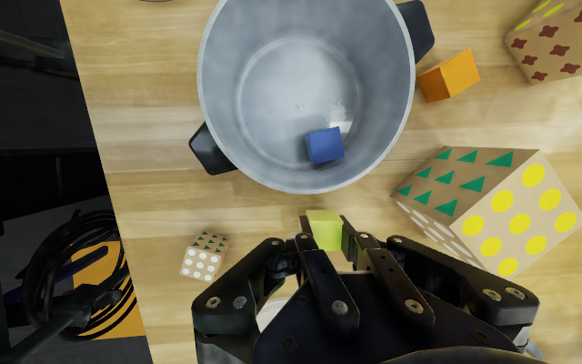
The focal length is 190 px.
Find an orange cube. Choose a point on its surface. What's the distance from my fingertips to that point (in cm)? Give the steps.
Where the fingertips would meet: pixel (321, 226), depth: about 16.6 cm
Orange cube: pixel (454, 71), depth: about 14.2 cm
Ahead = object depth - fingertip depth = 14.2 - 16.6 = -2.4 cm
Right of the fingertips: about 9.7 cm
Down from the fingertips: about -12.2 cm
Distance = sqrt(ahead^2 + right^2 + down^2) = sqrt((-2.4)^2 + 9.7^2 + (-12.2)^2) = 15.8 cm
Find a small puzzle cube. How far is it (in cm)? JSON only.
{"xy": [200, 251], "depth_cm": 16.0}
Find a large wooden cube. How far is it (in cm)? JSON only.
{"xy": [479, 204], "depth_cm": 11.9}
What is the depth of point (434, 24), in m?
0.16
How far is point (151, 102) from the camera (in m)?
0.16
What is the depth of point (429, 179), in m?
0.16
